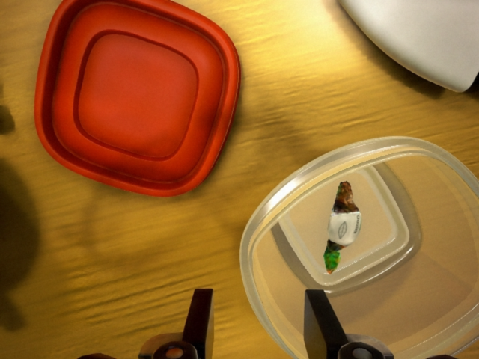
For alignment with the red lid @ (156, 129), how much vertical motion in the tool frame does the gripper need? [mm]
67 millimeters up
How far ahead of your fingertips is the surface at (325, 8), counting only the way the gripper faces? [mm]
92 millimeters
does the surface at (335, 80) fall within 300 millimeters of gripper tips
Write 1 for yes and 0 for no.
1
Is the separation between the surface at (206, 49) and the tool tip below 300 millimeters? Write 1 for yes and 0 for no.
1
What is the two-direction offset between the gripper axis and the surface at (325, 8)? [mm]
41 millimeters to the right and 135 millimeters up
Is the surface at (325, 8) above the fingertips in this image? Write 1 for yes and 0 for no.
1
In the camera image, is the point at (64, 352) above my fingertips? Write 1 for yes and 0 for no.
0
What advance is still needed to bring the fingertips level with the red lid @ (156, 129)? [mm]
92 millimeters
